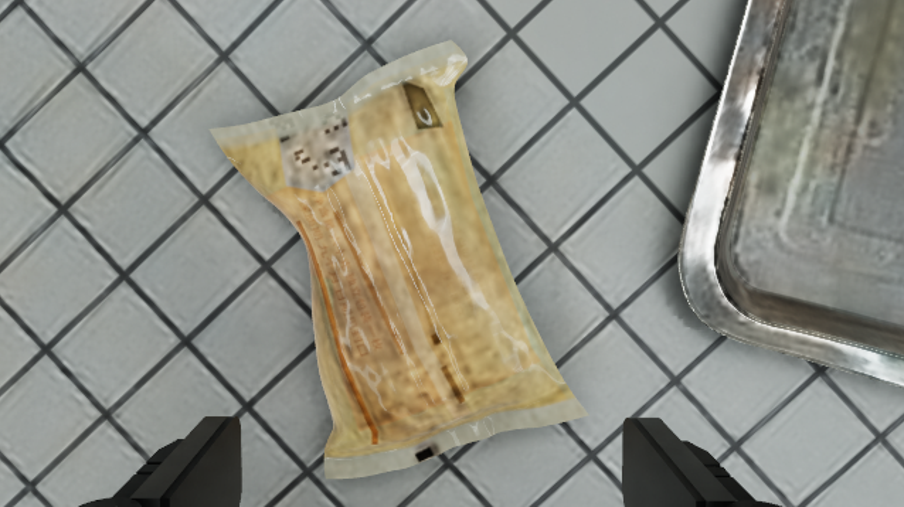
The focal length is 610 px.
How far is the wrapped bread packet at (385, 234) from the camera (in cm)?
24.2
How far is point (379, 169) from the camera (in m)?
0.22
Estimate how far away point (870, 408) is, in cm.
25.6
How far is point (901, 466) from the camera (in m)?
0.26
